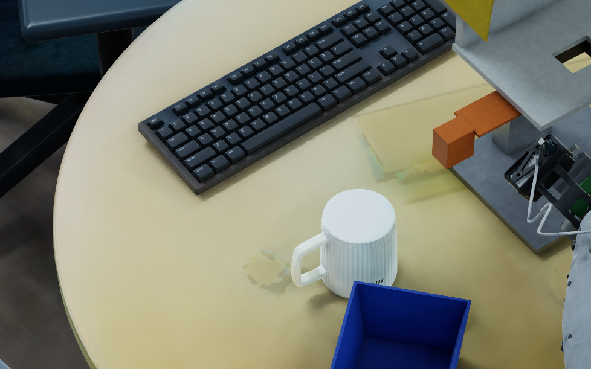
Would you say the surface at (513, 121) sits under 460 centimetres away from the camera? Yes.
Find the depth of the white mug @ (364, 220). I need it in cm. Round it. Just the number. 214
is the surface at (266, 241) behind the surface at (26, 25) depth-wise No.
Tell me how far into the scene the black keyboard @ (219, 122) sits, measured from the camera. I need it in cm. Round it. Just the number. 235
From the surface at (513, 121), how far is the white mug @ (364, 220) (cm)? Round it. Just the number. 26
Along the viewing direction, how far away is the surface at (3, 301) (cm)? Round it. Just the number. 315
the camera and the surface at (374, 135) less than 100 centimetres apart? No.
